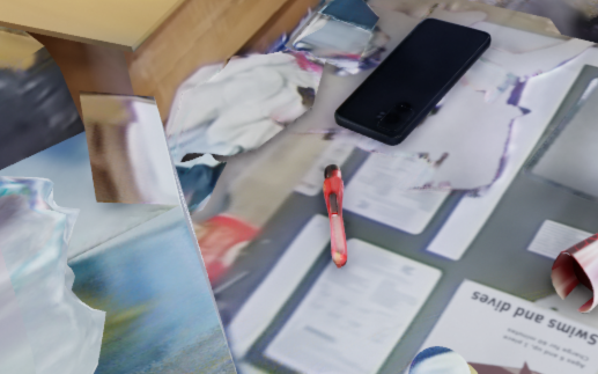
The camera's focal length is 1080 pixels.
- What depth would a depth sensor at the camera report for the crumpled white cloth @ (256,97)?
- 1.016 m
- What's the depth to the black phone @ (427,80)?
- 1.012 m
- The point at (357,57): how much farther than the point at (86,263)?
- 0.394 m
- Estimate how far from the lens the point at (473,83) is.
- 1.013 m
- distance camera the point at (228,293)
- 0.893 m
